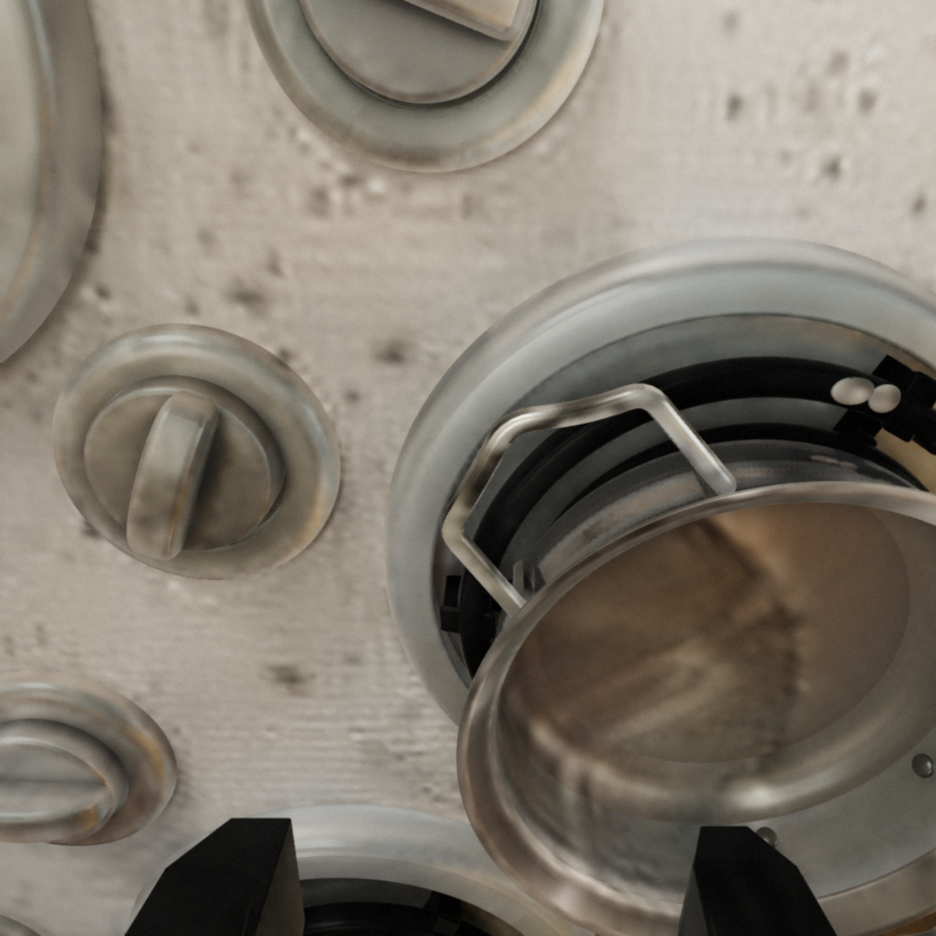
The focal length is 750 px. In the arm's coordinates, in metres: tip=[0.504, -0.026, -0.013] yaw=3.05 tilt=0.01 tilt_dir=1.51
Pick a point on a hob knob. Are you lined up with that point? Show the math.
Hob knob: pixel (195, 491)
Where the gripper would land: (489, 747)
Offset right in the picture ≈ -0.053 m
Offset up in the picture ≈ 0.028 m
Picture right, in the arm's axes = (cos(yaw), sin(yaw)) = (cos(3.05), sin(3.05)) = (-0.996, 0.091)
Picture up, in the arm's axes = (-sin(yaw), cos(yaw)) = (-0.091, -0.996)
Move = offset right × picture right + offset up × picture up = -0.053 × (-0.996, 0.091) + 0.028 × (-0.091, -0.996) = (0.050, -0.033) m
Target = tip + move = (0.504, -0.026) + (0.050, -0.033) = (0.554, -0.059) m
Length of the move = √(0.050² + (-0.033)²) = 0.060 m
Lined up (within 0.02 m)? 0.060 ≥ 0.02, so no
